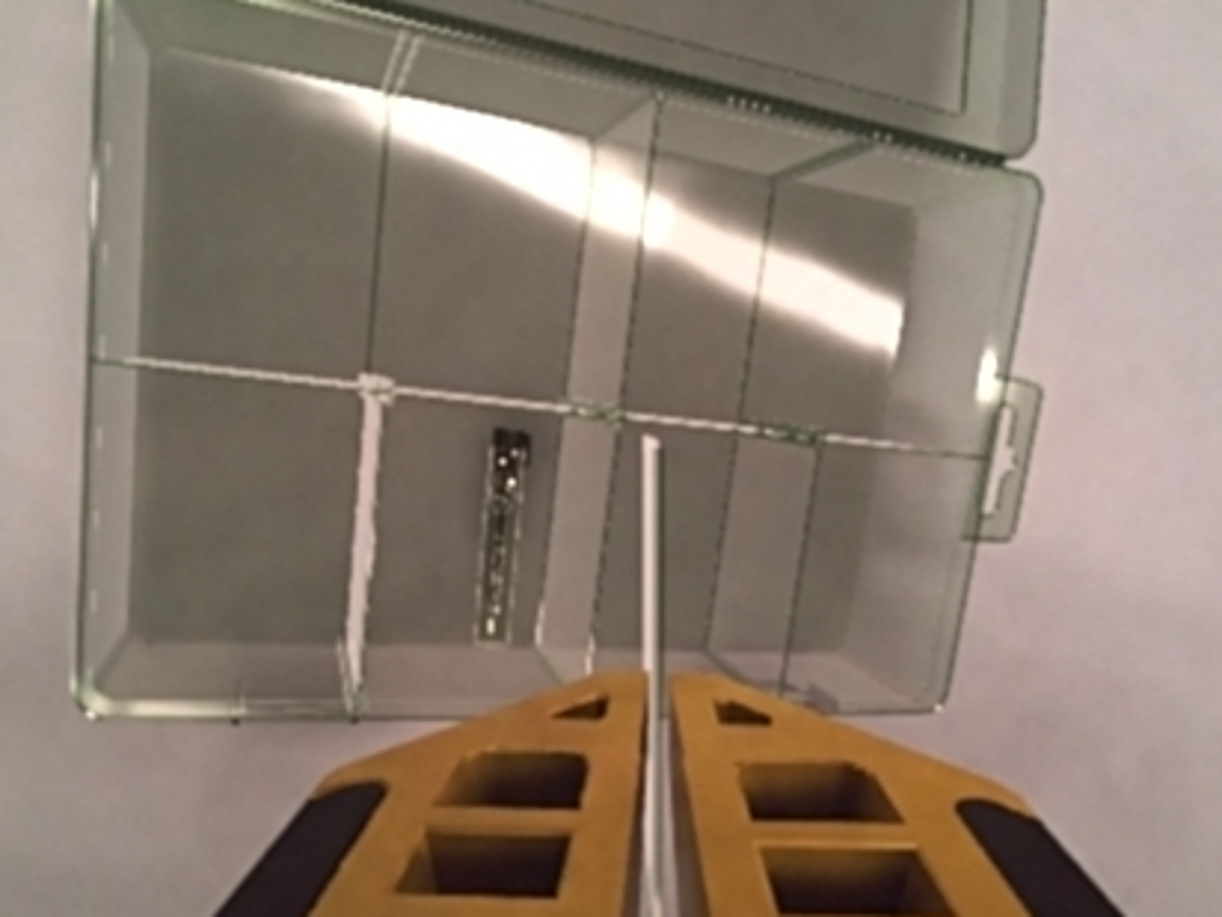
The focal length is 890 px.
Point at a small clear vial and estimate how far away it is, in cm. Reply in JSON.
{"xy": [493, 580], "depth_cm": 20.9}
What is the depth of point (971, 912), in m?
0.055
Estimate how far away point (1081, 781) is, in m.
0.299
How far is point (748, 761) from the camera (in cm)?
7.5
